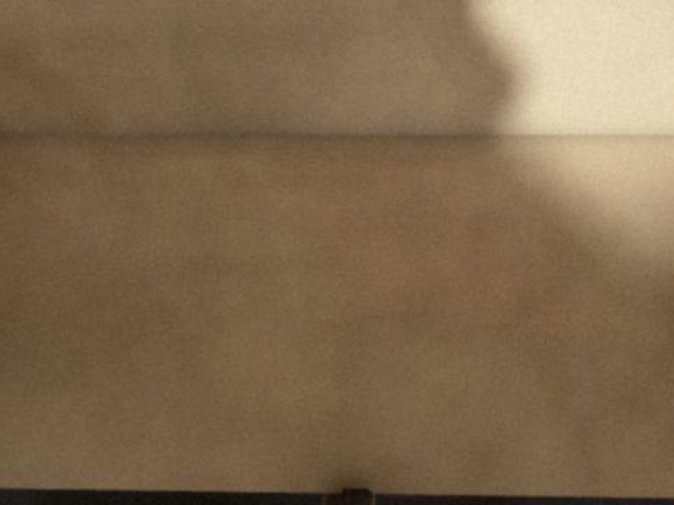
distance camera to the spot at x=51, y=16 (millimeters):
182
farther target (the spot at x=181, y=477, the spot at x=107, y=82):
spot at x=107, y=82
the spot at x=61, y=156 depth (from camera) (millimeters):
191
